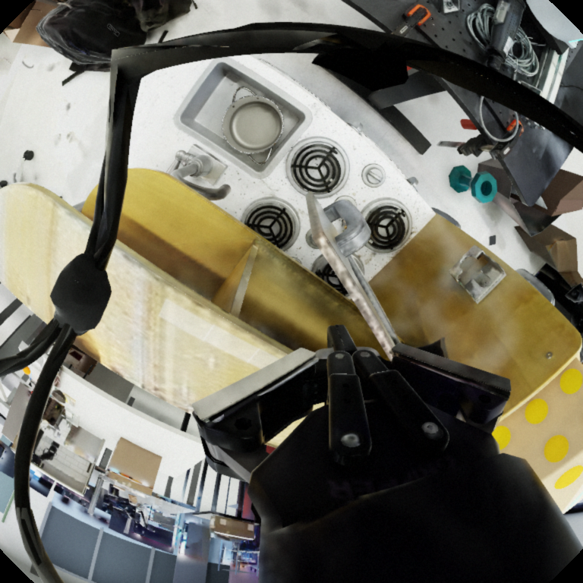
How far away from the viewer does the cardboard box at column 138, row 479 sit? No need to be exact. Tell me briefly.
Approximately 108 cm.
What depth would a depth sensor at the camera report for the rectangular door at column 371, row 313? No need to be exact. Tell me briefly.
Somewhere near 21 cm.
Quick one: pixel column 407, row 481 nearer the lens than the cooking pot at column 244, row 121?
yes
